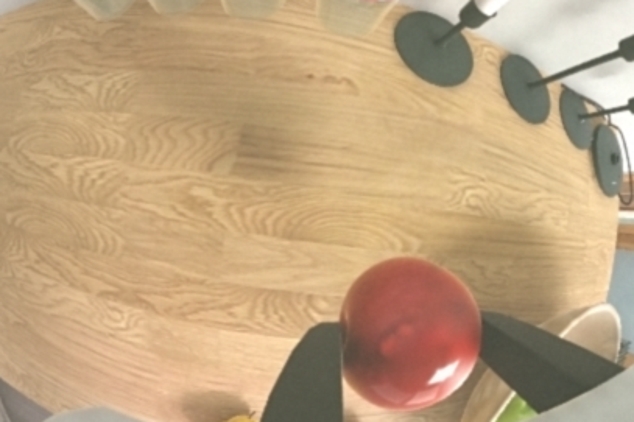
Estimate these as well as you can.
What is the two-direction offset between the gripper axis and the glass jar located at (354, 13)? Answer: left: 2.2 centimetres / up: 25.0 centimetres
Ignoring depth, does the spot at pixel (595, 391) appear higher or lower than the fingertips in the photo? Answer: lower
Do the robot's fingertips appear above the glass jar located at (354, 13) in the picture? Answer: no
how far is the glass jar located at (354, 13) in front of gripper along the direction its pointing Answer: about 7.1 centimetres
